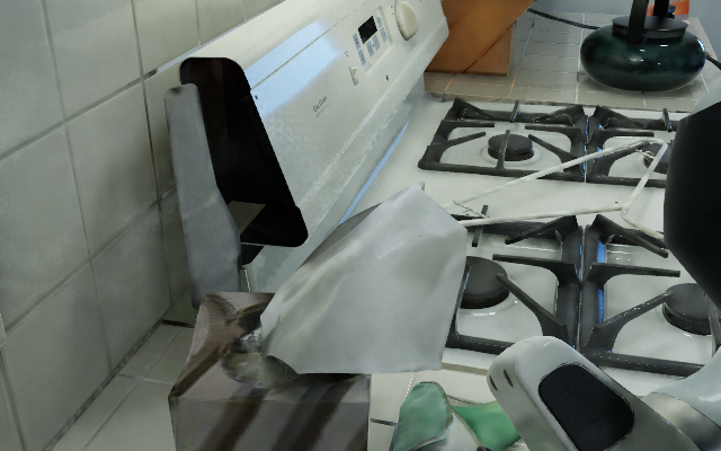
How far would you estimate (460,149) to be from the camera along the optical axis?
1.186 metres

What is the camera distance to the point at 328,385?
43.6 cm

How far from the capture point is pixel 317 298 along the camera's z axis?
1.477 feet

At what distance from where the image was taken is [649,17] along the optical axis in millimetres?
1375

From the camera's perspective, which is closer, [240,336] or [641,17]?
[240,336]

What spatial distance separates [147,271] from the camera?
686 millimetres

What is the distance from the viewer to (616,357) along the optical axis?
67.0 centimetres

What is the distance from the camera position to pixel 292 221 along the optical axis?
703 mm

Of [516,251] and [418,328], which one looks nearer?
[418,328]

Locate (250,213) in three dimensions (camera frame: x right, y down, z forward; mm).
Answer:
(-130, -14, 912)

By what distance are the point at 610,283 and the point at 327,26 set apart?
15.84 inches

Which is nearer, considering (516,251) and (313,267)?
(313,267)

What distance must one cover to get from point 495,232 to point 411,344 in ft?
1.556

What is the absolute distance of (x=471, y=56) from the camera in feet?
4.635

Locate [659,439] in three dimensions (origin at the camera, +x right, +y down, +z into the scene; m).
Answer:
(0.099, 0.071, 0.255)

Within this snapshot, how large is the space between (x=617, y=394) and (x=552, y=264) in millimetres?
530

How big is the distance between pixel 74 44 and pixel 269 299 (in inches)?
9.08
